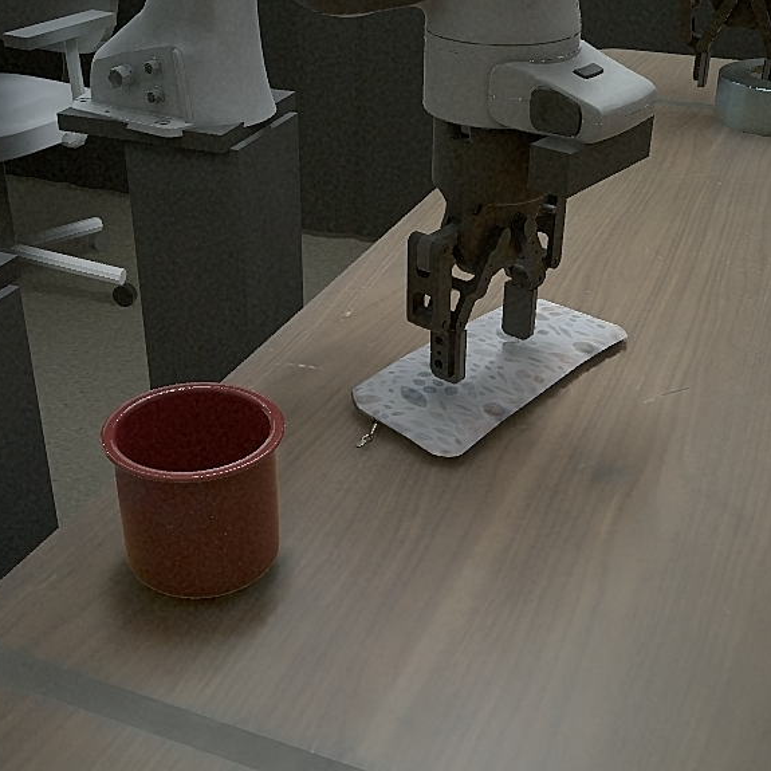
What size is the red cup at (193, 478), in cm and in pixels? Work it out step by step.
True span ≈ 11.3 cm
Edge pixels: (193, 382), (193, 598)
Apparent span = 598 - 382 = 216 px
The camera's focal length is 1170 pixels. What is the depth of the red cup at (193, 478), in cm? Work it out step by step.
Distance = focal length × true span / apparent span = 1170 × 11.3 / 216 = 61.2 cm
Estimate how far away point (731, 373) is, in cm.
78.8
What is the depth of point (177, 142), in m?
1.22
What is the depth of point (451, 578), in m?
0.60
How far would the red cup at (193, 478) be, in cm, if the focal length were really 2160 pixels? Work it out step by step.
Distance = focal length × true span / apparent span = 2160 × 11.3 / 216 = 113.0 cm
